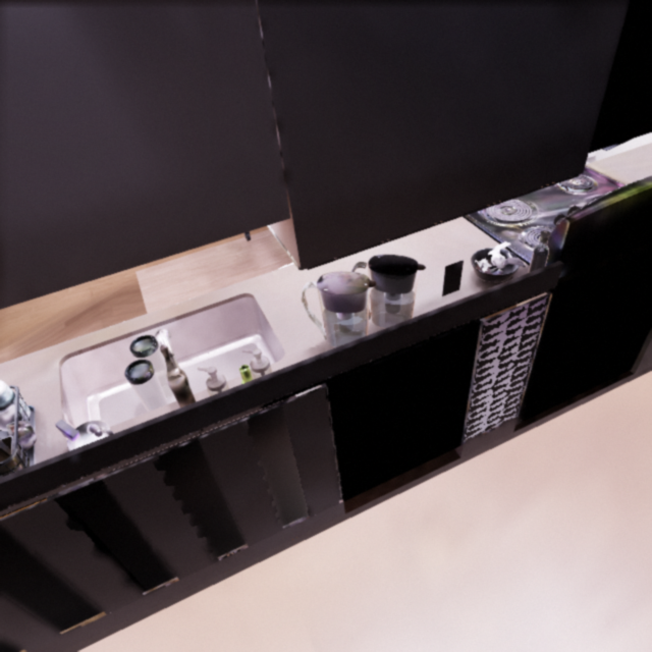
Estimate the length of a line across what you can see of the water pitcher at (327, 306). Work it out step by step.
Physical size ≈ 21.8 cm
Opposite edges: (301, 302), (368, 313)
Size in pixels = √((368 − 301)² + (313 − 302)²) = 68 px
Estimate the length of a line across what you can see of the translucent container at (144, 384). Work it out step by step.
Physical size ≈ 8.5 cm
Opposite edges: (133, 389), (158, 379)
Size in pixels = √((158 − 133)² + (389 − 379)²) = 27 px
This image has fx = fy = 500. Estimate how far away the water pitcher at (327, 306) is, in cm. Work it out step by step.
Distance = focal length × physical size / size in pixels = 500 × 21.8 / 68 = 160.3 cm
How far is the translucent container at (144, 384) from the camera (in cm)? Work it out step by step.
Distance = focal length × physical size / size in pixels = 500 × 8.5 / 27 = 157.4 cm
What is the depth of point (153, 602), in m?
1.968
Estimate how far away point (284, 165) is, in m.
1.078
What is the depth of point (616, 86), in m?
1.349
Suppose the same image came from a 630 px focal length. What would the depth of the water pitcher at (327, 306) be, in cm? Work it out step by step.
Distance = focal length × physical size / size in pixels = 630 × 21.8 / 68 = 202.0 cm
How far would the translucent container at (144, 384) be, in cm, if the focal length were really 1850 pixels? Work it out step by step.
Distance = focal length × physical size / size in pixels = 1850 × 8.5 / 27 = 582.4 cm
